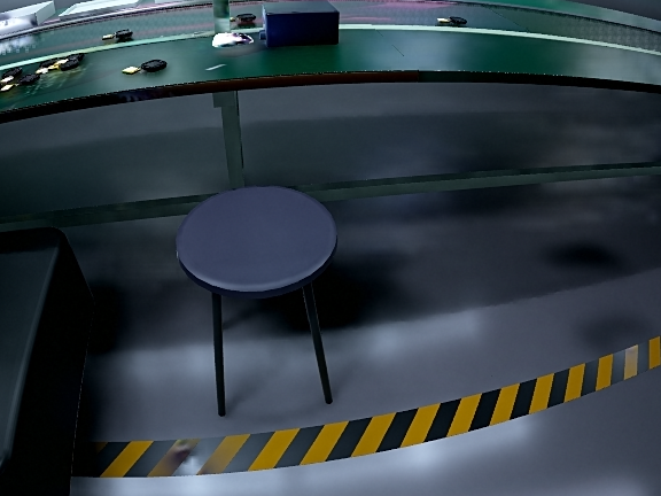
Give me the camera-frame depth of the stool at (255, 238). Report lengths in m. 0.76
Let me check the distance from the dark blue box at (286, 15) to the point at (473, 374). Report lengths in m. 0.91
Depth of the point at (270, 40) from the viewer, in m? 0.85
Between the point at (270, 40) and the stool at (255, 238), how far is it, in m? 0.41
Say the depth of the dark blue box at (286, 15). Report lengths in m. 0.82
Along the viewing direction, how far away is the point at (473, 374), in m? 1.05
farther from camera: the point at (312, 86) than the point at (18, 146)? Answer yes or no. Yes
